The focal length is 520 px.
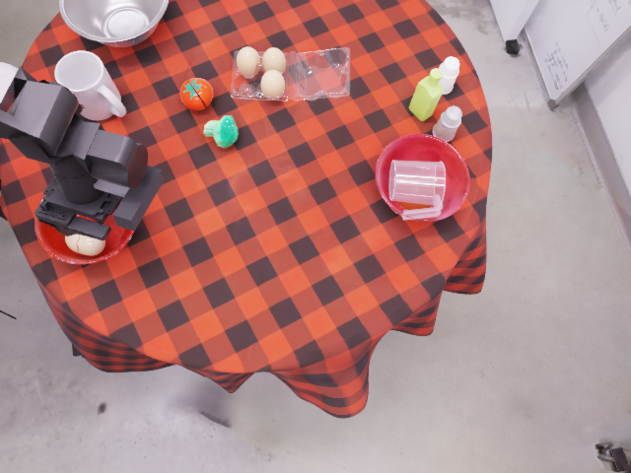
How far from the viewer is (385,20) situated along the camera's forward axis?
105.8cm

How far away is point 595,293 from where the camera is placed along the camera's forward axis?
1.661 meters

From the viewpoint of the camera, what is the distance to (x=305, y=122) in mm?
975

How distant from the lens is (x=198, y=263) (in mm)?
881

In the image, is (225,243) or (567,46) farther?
(567,46)

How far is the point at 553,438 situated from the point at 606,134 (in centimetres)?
99.6

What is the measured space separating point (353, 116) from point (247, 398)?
3.015ft

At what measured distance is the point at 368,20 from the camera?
1057 millimetres

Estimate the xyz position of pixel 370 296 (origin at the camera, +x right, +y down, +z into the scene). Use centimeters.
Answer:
(9.2, 10.1, 87.5)

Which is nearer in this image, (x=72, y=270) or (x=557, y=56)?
(x=72, y=270)

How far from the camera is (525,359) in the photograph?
1.585 m

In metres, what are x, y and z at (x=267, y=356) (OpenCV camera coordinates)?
(-0.077, 0.193, 0.837)

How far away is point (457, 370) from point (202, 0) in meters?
1.214

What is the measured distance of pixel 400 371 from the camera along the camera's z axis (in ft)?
5.108

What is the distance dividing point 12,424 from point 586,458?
164.3 centimetres

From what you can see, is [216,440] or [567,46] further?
[567,46]

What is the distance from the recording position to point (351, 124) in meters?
0.978

